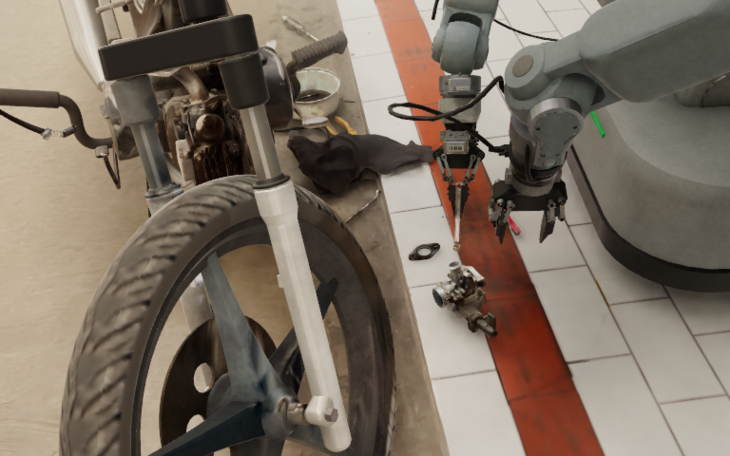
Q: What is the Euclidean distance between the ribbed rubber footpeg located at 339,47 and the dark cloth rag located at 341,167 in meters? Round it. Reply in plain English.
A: Looks like 0.3 meters.
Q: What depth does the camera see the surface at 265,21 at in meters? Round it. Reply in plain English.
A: That's 2.3 meters.
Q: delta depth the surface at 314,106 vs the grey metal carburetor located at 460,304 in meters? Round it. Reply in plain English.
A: Close to 0.6 meters.
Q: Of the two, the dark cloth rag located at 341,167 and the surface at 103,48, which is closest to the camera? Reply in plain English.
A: Closer: the surface at 103,48
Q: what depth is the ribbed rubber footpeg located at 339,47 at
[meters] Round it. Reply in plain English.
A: Its depth is about 1.5 meters.
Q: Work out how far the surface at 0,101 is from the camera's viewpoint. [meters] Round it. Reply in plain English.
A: About 1.4 meters.
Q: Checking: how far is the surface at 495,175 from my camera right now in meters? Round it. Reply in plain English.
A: About 1.7 meters.
